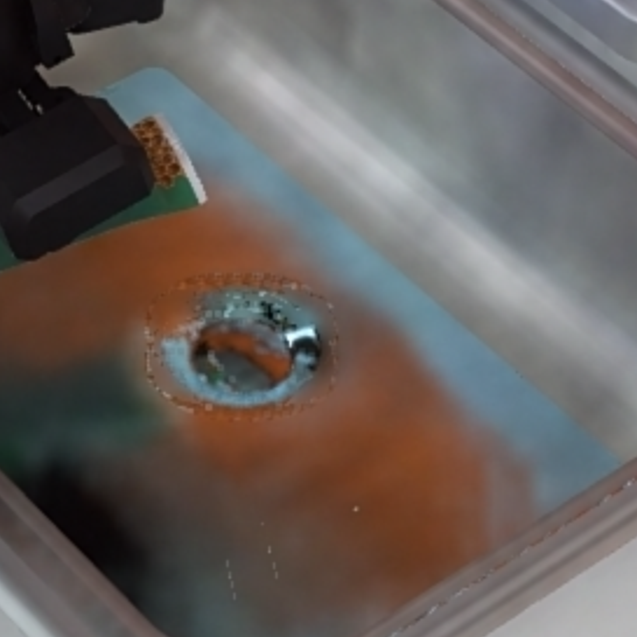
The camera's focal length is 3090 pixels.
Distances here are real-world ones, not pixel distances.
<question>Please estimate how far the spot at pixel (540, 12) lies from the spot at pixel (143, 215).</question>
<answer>0.2 m</answer>
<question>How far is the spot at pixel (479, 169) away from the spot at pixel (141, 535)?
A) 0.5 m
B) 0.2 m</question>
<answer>B) 0.2 m</answer>
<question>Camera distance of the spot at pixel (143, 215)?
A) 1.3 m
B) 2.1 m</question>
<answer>A) 1.3 m</answer>
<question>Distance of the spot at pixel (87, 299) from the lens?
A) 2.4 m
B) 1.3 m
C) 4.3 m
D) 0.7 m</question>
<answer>B) 1.3 m</answer>
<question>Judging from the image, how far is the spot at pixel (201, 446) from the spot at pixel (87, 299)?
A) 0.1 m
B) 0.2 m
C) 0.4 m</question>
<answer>A) 0.1 m</answer>
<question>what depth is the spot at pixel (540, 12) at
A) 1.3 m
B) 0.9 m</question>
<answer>A) 1.3 m</answer>
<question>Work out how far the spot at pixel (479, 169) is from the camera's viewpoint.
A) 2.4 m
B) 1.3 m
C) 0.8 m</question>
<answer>B) 1.3 m</answer>
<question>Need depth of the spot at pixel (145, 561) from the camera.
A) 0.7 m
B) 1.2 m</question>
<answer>B) 1.2 m</answer>
